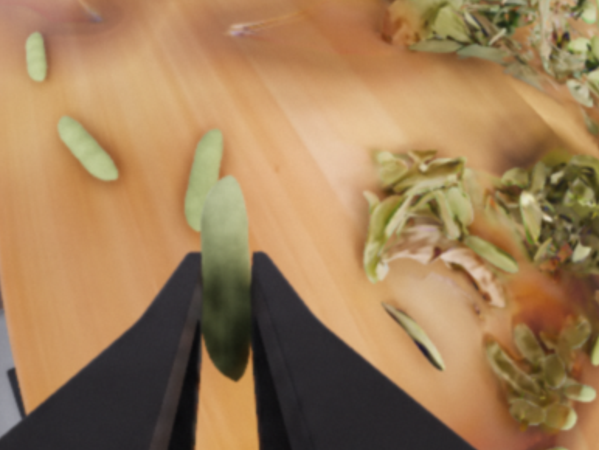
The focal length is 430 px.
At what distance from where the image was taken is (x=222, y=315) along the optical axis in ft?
0.32

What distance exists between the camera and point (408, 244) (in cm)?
15.9

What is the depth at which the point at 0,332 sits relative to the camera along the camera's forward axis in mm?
652

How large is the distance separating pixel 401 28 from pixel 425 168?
0.11 metres

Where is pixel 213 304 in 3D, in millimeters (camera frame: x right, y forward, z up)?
(-20, 100, -19)

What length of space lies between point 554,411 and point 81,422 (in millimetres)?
184

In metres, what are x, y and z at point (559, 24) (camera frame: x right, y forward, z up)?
(0.188, 0.245, 0.133)

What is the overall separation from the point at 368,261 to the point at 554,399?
0.343ft

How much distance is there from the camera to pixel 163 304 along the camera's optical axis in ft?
0.23

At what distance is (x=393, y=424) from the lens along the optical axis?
44mm

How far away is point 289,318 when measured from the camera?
6.8 cm

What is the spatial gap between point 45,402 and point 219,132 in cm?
17.0

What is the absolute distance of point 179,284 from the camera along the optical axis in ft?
0.25

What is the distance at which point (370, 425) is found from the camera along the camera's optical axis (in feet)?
0.14

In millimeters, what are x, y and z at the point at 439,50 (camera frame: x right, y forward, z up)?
(88, 239, 102)

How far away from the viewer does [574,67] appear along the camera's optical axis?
23.6 cm
